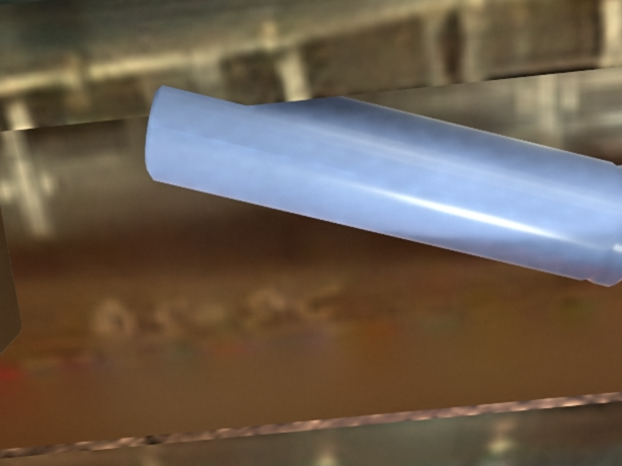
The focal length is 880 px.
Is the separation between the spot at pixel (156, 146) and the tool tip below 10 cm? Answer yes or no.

yes

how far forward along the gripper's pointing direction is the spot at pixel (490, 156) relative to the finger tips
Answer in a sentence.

The forward distance from the fingertips along the gripper's pointing direction to the spot at pixel (490, 156) is 3.7 cm.

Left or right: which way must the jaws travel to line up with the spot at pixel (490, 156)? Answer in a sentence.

To bring the tool in line with the spot at pixel (490, 156), nudge it right.

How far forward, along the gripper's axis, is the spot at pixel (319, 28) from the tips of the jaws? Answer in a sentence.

The approach-axis offset between the TCP and the spot at pixel (319, 28) is 3.6 cm.

